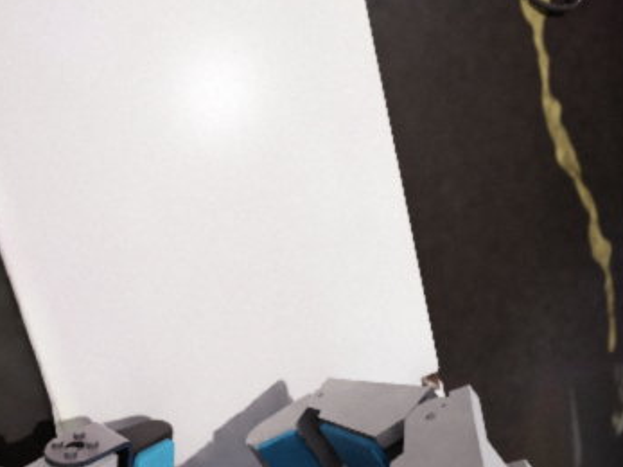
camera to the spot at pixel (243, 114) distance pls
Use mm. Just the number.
188

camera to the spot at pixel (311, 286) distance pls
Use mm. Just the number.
213

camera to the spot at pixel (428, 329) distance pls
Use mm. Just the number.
244

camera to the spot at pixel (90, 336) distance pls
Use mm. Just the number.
169

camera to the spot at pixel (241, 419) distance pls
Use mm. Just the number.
205

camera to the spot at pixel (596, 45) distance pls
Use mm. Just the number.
330

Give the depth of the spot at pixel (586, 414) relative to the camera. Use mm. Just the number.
361

